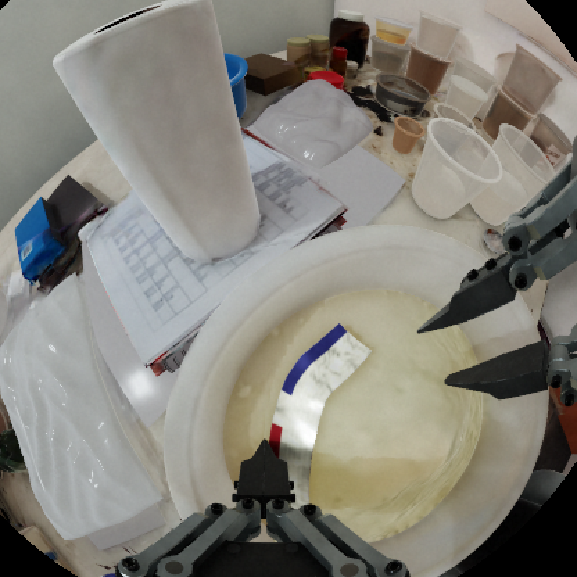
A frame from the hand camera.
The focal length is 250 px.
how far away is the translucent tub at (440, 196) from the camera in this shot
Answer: 25.8 centimeters
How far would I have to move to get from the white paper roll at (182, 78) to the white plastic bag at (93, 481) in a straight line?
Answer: 34.9 centimeters
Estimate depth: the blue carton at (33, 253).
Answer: 21.5 centimeters
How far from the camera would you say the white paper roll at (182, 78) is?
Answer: 8.6 centimeters
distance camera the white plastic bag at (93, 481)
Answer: 15.2 centimeters
